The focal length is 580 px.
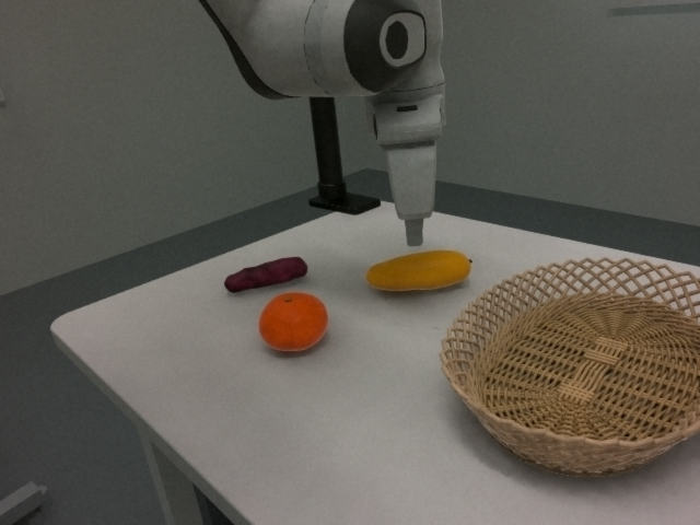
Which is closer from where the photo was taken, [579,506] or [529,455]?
[579,506]

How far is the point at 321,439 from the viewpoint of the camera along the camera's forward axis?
49.8 cm

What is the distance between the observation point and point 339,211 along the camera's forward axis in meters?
1.033

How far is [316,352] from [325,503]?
8.21 inches

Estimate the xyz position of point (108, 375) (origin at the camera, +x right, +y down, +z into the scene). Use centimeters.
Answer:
(-25.8, 12.1, 62.3)

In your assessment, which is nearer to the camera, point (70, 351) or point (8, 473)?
point (70, 351)

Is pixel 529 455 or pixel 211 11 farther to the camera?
pixel 211 11

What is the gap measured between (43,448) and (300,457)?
1526 millimetres

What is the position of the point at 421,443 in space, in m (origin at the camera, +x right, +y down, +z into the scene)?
(0.059, 0.149, 0.481)

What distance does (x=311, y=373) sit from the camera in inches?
23.20

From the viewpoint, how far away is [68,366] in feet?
6.867

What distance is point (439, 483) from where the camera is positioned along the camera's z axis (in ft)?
1.442

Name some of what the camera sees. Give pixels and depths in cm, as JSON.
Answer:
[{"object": "brown wicker basket", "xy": [558, 452], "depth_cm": 41.3}, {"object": "orange fruit", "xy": [295, 313], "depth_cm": 60.4}, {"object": "yellow mango", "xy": [416, 265], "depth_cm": 70.4}]

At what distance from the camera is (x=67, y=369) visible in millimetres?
2080

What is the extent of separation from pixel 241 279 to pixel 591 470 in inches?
19.13

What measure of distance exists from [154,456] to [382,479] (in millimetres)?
451

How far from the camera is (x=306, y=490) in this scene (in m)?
0.447

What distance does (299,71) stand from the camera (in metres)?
0.543
